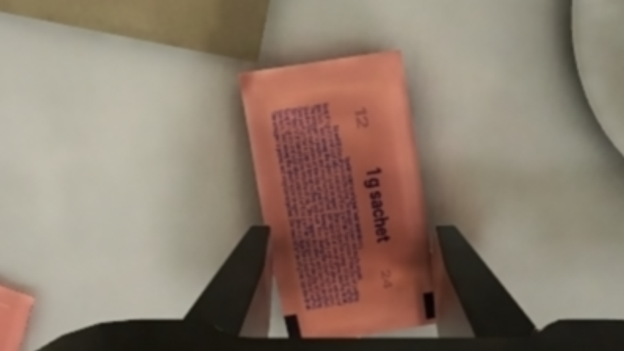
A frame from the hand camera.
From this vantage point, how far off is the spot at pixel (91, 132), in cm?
Approximately 17.2 centimetres.
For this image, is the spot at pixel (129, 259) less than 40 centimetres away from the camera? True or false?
True.
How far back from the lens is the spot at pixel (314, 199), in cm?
Close to 15.7 centimetres.
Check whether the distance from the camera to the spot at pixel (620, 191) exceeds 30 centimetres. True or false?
False.
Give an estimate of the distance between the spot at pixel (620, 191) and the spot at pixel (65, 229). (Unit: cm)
Around 13.4 centimetres, point to point.
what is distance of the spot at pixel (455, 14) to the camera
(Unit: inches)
Roughly 6.4 inches from the viewpoint.
